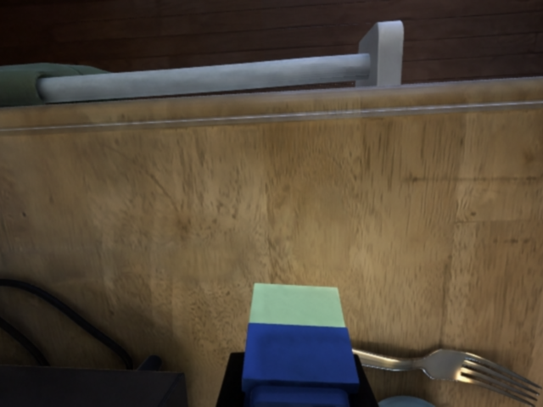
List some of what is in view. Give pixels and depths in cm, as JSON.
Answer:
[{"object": "silver fork", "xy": [437, 365], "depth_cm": 24.5}]

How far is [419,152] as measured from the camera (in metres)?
0.210

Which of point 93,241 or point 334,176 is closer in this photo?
point 334,176

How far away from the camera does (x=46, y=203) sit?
242 mm

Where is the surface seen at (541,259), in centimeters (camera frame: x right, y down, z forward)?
(18.5, 3.8, 22.0)

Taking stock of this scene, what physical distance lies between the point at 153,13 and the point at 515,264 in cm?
117.9

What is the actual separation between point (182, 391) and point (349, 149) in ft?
0.684

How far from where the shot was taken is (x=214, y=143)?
8.67 inches

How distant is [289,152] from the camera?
0.217 meters

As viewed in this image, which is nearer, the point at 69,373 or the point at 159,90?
the point at 69,373

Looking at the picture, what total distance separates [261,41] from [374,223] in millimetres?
977

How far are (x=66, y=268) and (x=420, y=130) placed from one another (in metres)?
0.273

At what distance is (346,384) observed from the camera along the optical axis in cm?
8.8

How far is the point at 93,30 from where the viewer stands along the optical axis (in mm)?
1079

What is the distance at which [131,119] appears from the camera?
8.81 inches

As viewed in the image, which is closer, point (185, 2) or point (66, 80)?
point (66, 80)

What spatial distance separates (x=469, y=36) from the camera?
3.222 ft

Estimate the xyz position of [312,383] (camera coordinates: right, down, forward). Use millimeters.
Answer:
(11, 49, 89)
